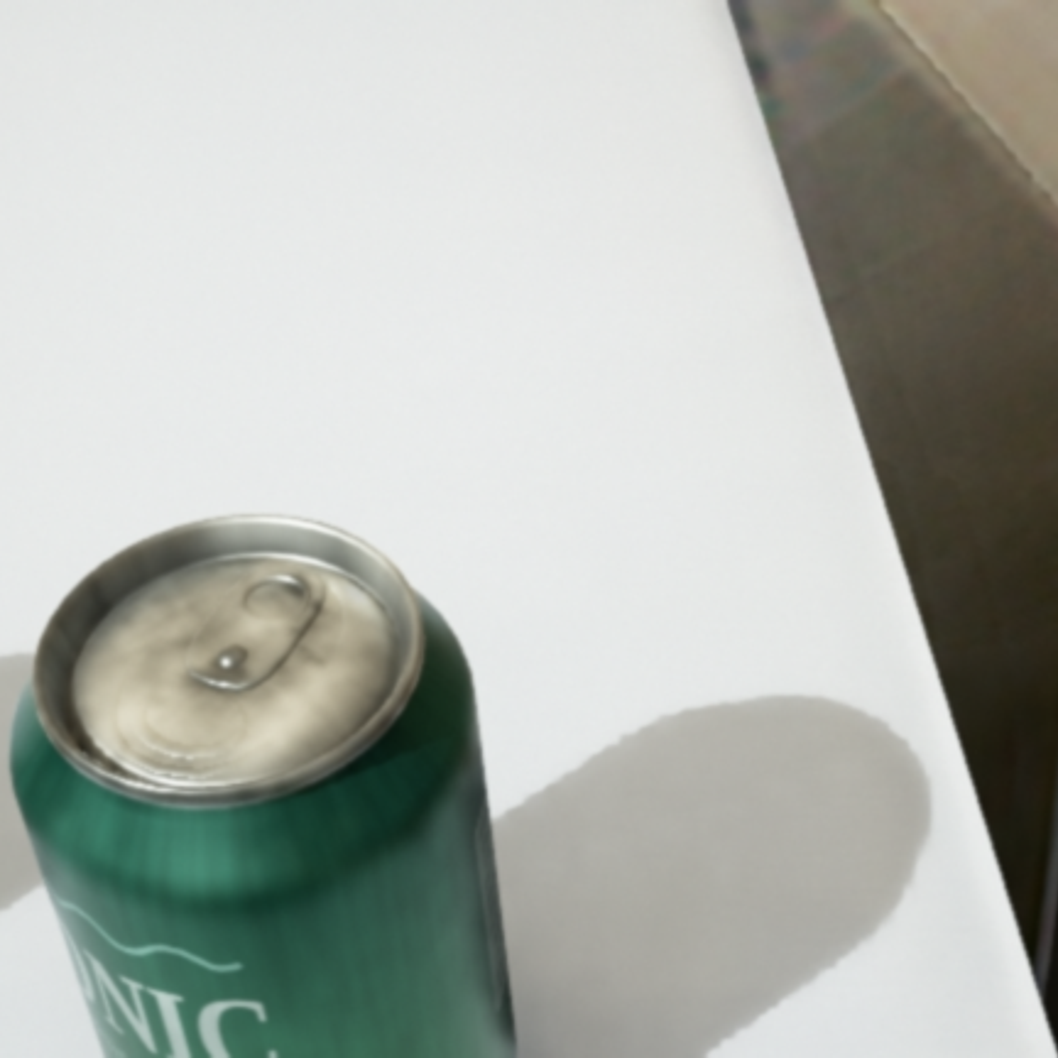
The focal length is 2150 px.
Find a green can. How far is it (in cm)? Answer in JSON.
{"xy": [265, 804], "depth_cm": 28.5}
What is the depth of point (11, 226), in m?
0.577
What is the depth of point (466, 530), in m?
0.490
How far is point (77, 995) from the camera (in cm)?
39.9
